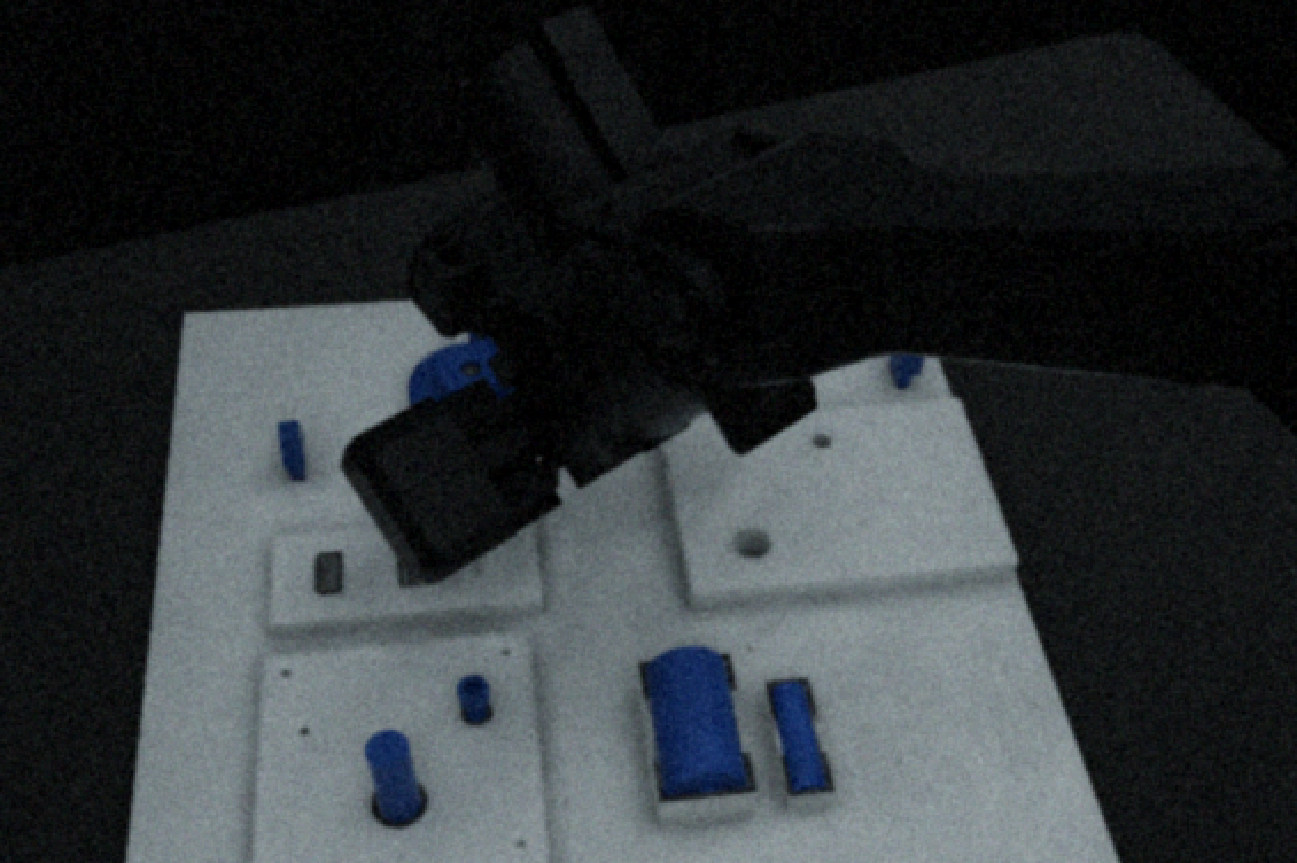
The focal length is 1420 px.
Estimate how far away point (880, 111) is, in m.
0.891
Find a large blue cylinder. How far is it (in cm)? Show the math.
Pixel: (680, 687)
Opposite edges: (682, 647), (706, 791)
Size in pixels = √((706 - 682)² + (791 - 647)²) = 146 px
Actual size ≈ 6.1 cm
Depth = focal length · actual size / size in pixels = 1420 · 6.1 / 146 = 59.3 cm
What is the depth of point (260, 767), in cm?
56.1
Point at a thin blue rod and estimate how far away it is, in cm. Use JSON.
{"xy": [804, 765], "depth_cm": 57.1}
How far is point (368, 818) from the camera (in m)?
0.550
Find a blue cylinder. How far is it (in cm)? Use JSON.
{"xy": [386, 781], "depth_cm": 52.6}
